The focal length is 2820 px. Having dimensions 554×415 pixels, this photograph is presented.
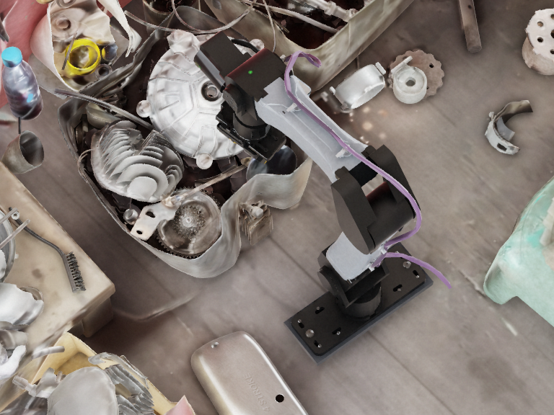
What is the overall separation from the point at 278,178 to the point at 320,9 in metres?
0.29

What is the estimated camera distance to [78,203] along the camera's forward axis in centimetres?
418.4

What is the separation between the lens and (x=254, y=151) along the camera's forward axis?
3914 millimetres

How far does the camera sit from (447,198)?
417.2cm

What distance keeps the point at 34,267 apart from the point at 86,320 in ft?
0.35

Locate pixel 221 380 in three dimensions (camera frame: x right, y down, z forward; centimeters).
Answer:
(-8.0, 24.6, 402.7)

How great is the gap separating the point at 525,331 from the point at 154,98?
2.087ft

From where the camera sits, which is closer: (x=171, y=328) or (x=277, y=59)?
(x=277, y=59)

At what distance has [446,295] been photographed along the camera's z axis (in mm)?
4108

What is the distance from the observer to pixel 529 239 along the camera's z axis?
157.52 inches

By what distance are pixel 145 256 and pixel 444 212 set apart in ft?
1.46

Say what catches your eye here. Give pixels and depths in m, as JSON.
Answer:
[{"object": "metal engine cover", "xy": [249, 387], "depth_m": 4.015}, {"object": "dark wire brush", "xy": [73, 288], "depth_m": 3.982}, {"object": "thin curved wire", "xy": [179, 19], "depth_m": 4.145}]

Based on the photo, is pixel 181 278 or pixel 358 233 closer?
pixel 358 233

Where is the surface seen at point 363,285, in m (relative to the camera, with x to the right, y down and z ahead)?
(0.123, 0.110, 3.985)

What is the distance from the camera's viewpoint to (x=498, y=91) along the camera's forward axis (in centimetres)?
424.2

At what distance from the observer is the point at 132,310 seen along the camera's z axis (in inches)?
161.85

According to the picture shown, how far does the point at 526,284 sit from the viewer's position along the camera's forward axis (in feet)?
13.06
